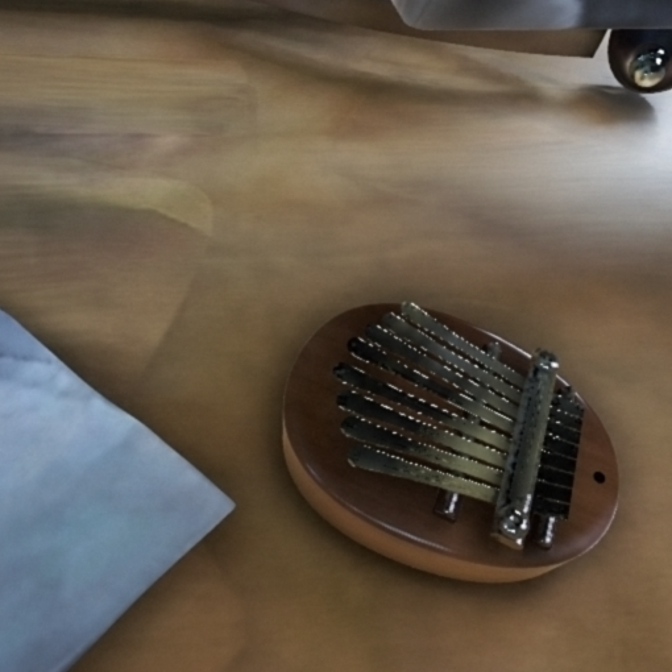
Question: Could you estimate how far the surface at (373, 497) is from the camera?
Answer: Around 10.2 cm.

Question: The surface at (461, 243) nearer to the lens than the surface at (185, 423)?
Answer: No.

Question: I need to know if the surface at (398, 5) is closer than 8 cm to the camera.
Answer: No.

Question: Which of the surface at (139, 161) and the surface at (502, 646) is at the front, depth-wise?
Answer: The surface at (502, 646).

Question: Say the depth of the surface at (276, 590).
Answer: Around 10.9 cm.

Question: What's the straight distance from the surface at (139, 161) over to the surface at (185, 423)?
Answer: Around 9.3 cm.

